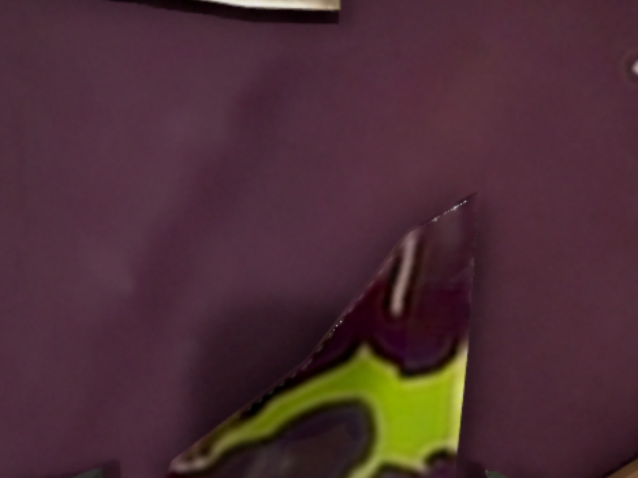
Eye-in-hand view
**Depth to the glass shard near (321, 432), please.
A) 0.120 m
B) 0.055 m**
A

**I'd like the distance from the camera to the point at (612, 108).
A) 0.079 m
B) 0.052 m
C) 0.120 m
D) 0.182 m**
C

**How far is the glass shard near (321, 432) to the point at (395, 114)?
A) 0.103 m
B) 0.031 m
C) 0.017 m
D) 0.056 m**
D

